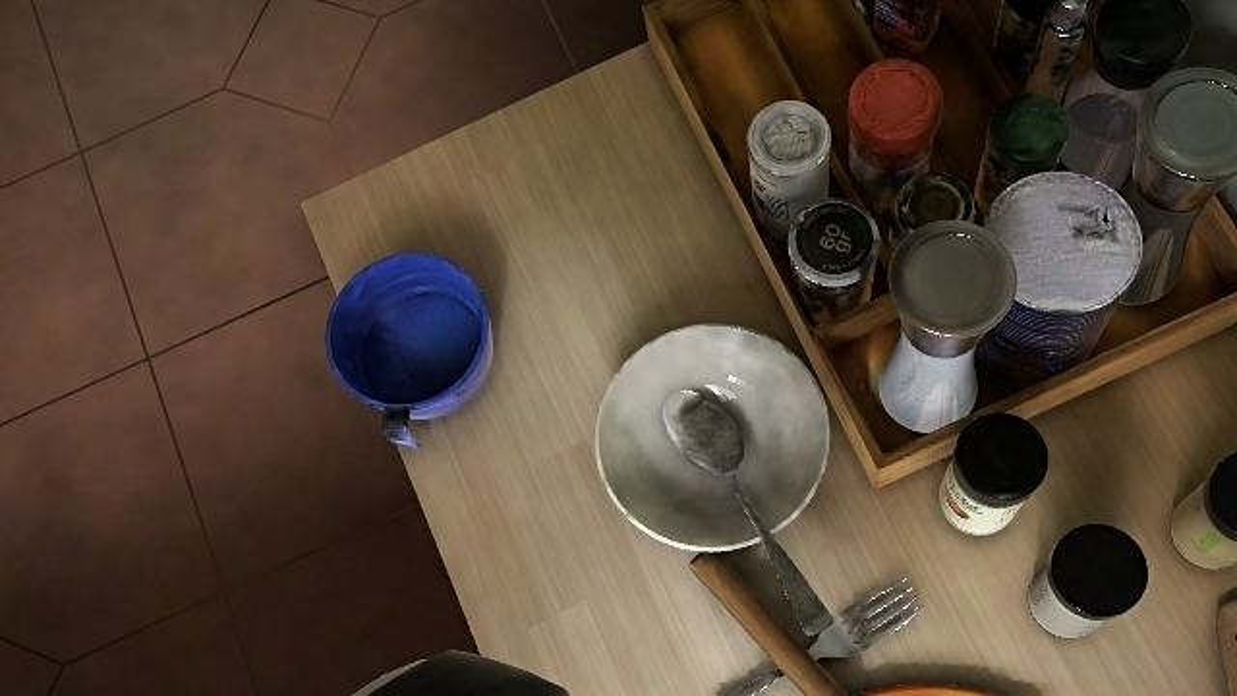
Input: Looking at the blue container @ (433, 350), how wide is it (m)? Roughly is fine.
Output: I'd put it at 0.11 m.
